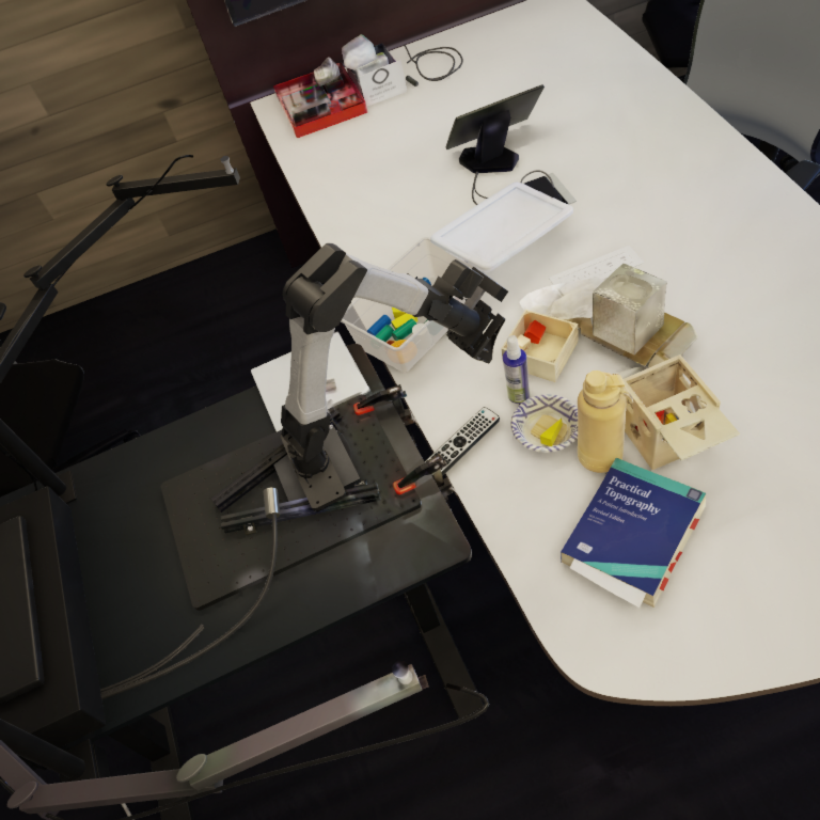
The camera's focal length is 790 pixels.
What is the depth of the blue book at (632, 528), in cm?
143.7
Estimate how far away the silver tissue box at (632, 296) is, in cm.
168.9
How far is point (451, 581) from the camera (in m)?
2.363
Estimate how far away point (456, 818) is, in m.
1.981
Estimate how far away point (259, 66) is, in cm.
267.4
